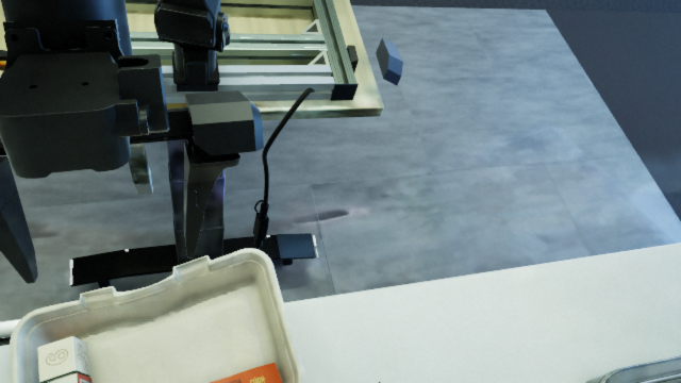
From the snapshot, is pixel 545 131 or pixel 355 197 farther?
pixel 545 131

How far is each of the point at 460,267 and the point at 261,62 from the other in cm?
102.9

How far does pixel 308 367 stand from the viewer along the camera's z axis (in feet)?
1.634

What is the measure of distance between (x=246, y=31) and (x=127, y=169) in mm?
848

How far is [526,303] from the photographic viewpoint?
1.928 ft

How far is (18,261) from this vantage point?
0.942 ft

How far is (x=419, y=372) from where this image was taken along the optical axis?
20.40 inches

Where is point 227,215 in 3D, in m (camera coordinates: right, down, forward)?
(-0.345, 0.073, 1.541)

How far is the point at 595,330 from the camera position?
58.8cm

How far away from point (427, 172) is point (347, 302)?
4.263ft

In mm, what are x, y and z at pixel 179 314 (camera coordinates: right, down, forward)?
(-151, 115, 474)

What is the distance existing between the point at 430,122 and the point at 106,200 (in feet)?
3.790

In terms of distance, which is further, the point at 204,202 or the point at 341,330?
the point at 341,330

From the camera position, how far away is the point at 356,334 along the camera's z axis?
52.6 cm

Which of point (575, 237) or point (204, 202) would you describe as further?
point (575, 237)

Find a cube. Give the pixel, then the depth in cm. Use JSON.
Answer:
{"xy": [75, 351], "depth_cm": 42.9}

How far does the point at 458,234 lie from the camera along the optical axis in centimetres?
167.9

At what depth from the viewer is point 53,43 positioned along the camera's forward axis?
0.243 metres
